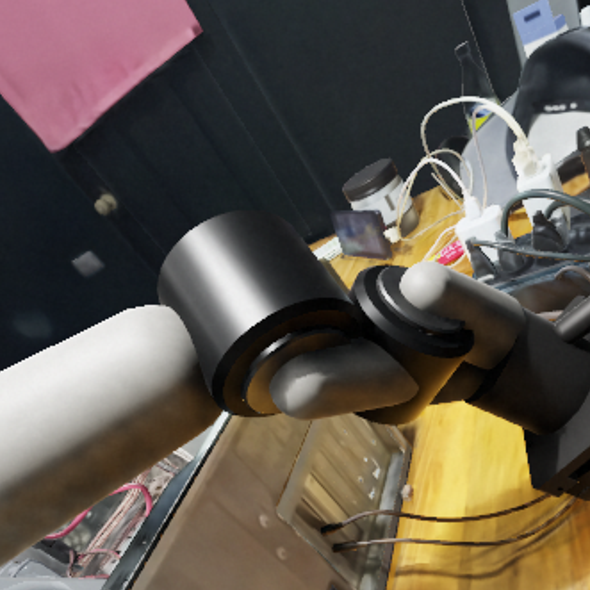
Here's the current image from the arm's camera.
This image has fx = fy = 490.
Operator: Let me know the depth of the white charger located at (526,157).
[a] 2 in [b] 4 in [c] 8 in [d] 16 in
Robot: [d] 16 in
Operator: From the camera, how far is point (88,492)?
[a] 7 in [b] 2 in [c] 14 in [d] 3 in
Robot: [a] 7 in
Operator: How distant is point (88,492) from the white charger located at (526,157)?
[a] 16 in [b] 31 in
Robot: [a] 16 in
